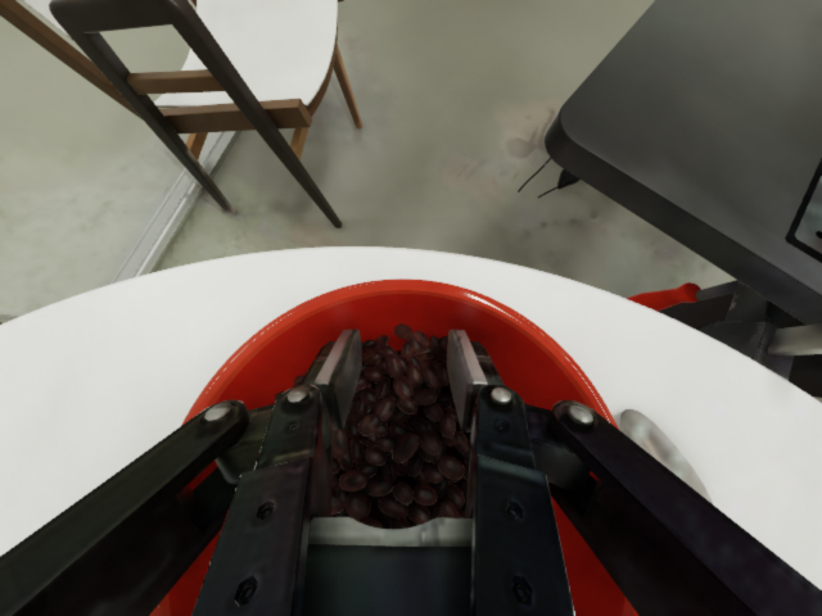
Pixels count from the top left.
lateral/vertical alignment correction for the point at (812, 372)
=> To line the gripper up with the point at (812, 372), it should move 414 mm to the right and 99 mm down.
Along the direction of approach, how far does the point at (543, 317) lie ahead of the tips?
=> The remaining forward travel before the fingers are even with the point at (543, 317) is 40 mm.
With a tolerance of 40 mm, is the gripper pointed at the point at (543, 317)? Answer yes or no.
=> No.
